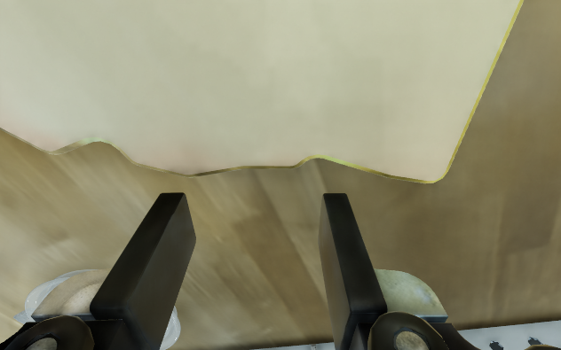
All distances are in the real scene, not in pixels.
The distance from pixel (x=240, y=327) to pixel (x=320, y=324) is 6.0 cm.
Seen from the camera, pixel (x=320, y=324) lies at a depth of 19.4 cm.
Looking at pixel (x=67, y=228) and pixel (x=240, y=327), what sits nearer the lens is pixel (x=67, y=228).
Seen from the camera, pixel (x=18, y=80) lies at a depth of 5.9 cm.
